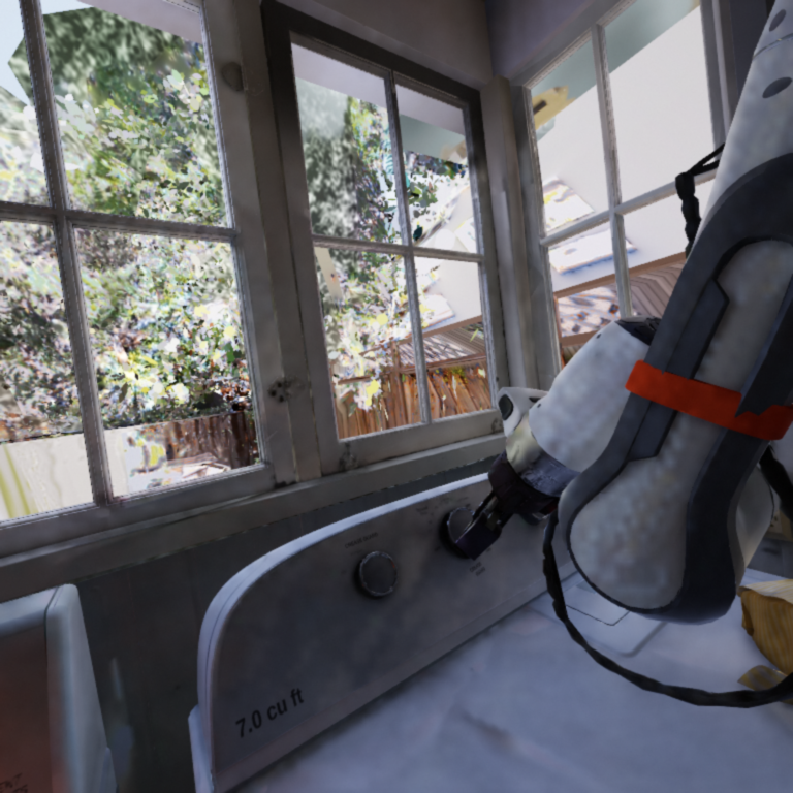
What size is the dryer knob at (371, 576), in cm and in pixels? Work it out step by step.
True size ≈ 5.4 cm
Edge pixels: (354, 576), (397, 576)
Size in the image = 397 - 354 = 43 px
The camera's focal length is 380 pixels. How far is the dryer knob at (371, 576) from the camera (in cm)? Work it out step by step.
Depth = focal length × true size / size in the image = 380 × 5.4 / 43 = 47.7 cm
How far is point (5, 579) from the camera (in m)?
0.47
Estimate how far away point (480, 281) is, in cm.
104.1
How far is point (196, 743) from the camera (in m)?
0.39
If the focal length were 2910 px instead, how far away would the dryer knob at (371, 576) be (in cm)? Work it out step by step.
Depth = focal length × true size / size in the image = 2910 × 5.4 / 43 = 365.4 cm
